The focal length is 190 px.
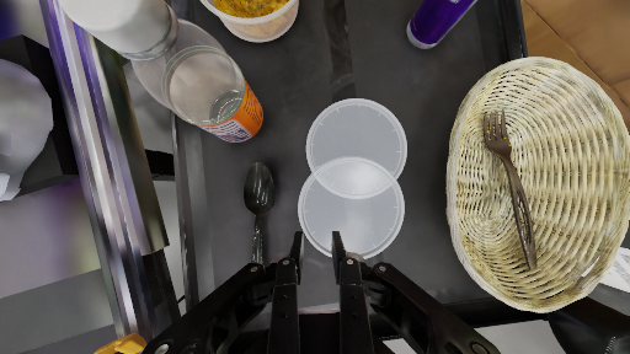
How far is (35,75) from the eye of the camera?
213mm

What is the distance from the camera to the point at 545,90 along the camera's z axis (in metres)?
0.196

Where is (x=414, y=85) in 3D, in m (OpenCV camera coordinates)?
(0.123, -0.114, 0.230)

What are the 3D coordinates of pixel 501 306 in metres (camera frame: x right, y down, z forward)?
(0.210, 0.147, 0.210)

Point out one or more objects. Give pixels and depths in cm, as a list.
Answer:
- metal spoon (256,187): 21.3 cm
- clear bottle (199,81): 11.3 cm
- basket (613,197): 17.2 cm
- fork (500,145): 21.3 cm
- clear plastic bowl (268,30): 20.8 cm

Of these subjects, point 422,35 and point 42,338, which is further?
point 42,338

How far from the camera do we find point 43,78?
22.0cm

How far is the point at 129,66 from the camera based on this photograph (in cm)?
104.4

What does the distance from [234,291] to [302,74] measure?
0.228 meters

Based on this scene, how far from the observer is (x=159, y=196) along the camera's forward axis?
1018mm

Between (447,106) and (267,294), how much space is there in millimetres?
276

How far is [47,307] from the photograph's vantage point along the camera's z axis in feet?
0.775

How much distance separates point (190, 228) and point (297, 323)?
19.4cm

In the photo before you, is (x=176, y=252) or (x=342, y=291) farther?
(x=176, y=252)

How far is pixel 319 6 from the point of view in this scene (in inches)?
9.10

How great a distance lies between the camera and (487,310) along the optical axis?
0.679 ft

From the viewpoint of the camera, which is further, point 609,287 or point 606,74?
point 609,287

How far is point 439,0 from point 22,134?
443mm
